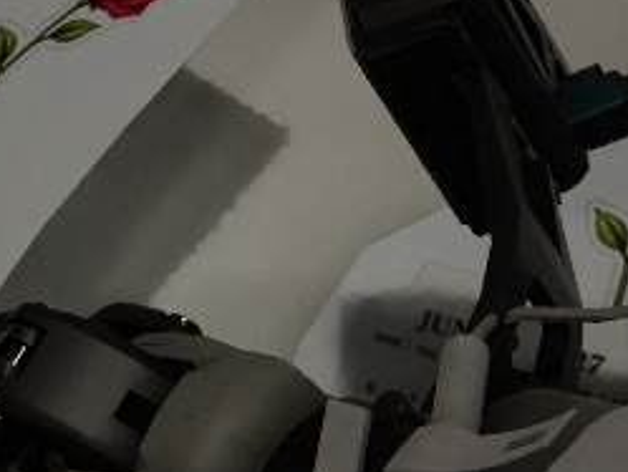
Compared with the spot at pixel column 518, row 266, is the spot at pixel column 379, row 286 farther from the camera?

Yes.

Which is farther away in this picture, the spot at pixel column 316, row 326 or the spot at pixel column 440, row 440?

The spot at pixel column 316, row 326.

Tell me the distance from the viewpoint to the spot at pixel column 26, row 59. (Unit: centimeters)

71.8 cm.

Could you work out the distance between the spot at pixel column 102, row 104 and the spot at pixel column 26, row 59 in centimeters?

3.0 cm.

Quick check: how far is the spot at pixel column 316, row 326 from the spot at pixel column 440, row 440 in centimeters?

23.9 cm.

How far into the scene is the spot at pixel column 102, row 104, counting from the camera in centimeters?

69.7 cm.

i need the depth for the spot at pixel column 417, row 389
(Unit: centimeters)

73.8 cm.

